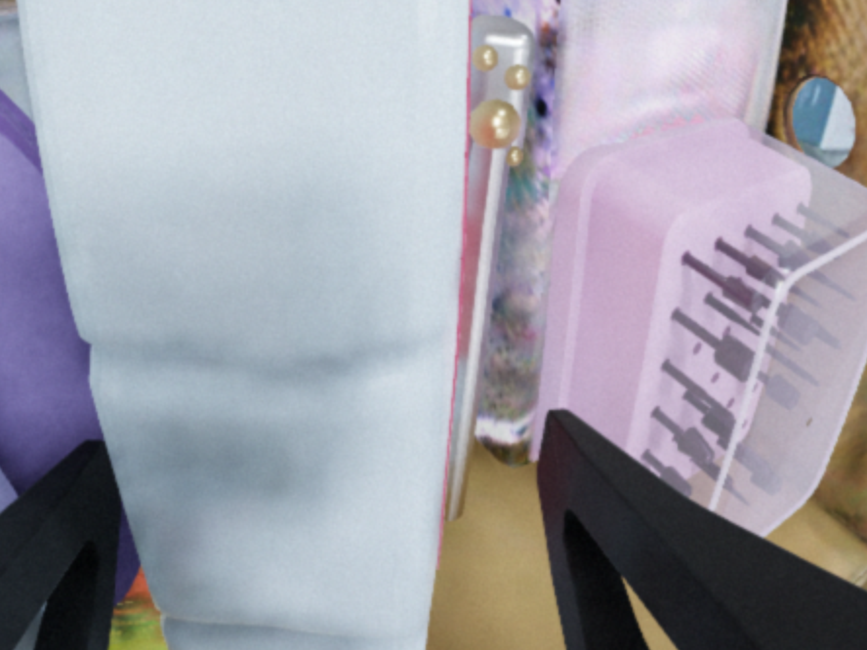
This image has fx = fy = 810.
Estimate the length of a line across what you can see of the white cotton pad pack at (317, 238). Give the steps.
Real span ≈ 3.6 cm
Opposite edges: (56, 238), (466, 238)
Span in the image = 466 − 56 = 410 px
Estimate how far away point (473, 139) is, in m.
0.14
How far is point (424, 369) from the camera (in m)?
0.07
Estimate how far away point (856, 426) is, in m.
0.17
